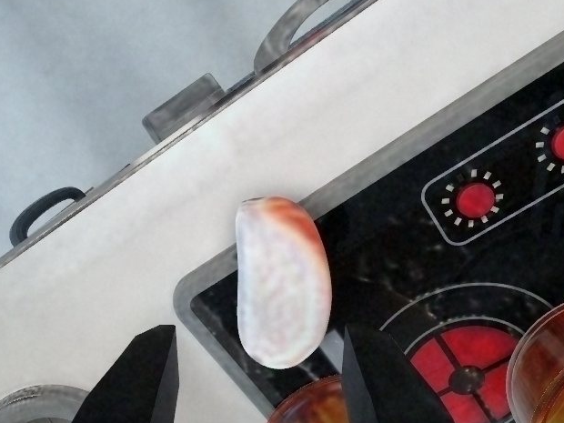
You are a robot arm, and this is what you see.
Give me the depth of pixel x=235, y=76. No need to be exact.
Looks like 76 centimeters.
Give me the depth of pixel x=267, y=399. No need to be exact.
Looks like 19 centimeters.
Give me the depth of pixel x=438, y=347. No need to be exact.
Looks like 18 centimeters.
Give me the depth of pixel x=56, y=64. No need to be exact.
Looks like 73 centimeters.
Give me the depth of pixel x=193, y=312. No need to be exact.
Looks like 17 centimeters.
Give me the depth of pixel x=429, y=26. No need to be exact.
Looks like 14 centimeters.
